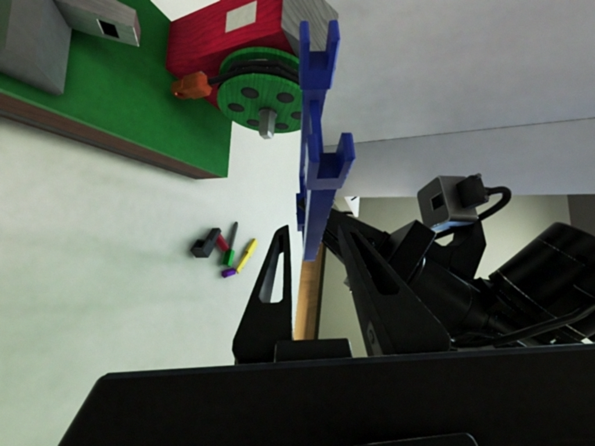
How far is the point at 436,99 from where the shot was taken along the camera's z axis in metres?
0.492

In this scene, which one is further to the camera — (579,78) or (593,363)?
(579,78)

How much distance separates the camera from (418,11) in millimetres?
335

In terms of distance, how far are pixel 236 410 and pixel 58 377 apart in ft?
0.773

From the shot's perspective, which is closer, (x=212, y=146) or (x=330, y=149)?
(x=212, y=146)

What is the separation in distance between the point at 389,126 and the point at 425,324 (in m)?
0.640

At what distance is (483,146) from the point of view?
0.627 m

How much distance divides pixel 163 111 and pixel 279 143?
321mm

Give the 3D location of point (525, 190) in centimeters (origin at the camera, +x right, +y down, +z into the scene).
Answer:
(79.2, -11.4, 79.2)

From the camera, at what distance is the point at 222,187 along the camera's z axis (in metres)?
0.336

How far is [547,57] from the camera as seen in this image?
380 mm

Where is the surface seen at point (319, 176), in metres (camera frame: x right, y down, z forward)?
(0.007, -0.016, 0.078)

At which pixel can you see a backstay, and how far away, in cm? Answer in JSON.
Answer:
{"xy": [322, 168], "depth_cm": 7.9}

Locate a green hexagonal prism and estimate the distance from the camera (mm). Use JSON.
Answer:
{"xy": [229, 255], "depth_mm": 334}

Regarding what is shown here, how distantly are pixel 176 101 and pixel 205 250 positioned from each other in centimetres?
16.2

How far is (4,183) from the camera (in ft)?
0.486

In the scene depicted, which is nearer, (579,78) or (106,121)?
(106,121)

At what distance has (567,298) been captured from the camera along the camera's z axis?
0.133 m

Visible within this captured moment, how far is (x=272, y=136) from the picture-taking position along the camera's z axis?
0.198 metres
